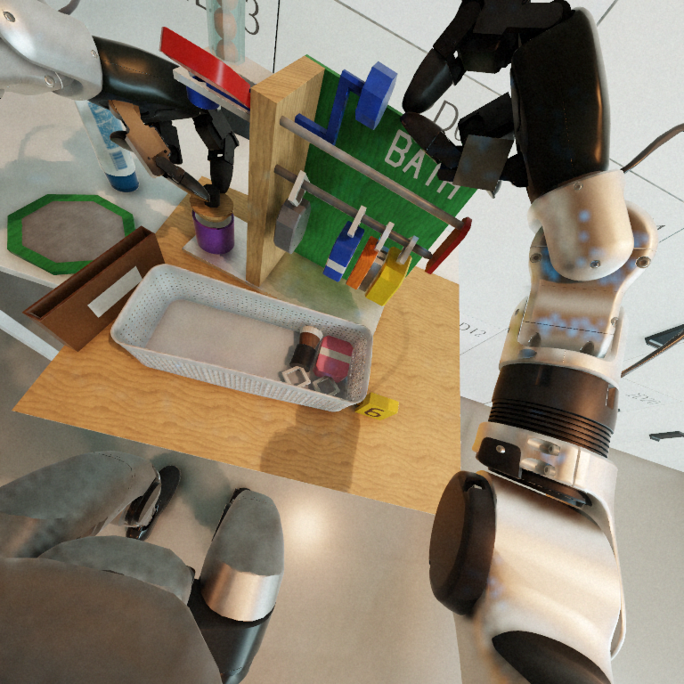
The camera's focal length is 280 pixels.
> how far apart the blue block at (343, 257) and the grey octagonal block at (286, 223)
(A) 3.9 centimetres (B) 6.2 centimetres
B
> Is the point at (384, 323) further back in the scene than the dark brown box at (78, 325)?
(A) No (B) Yes
B
> Does the point at (57, 149) appear closer to the camera than the blue block at (343, 257) in this picture?
(A) No (B) Yes
A
> How much distance lies between the dark brown box at (78, 325) and the point at (25, 499), point to point?
(A) 85.1 centimetres (B) 39.8 centimetres (C) 18.6 centimetres (D) 8.7 centimetres
C
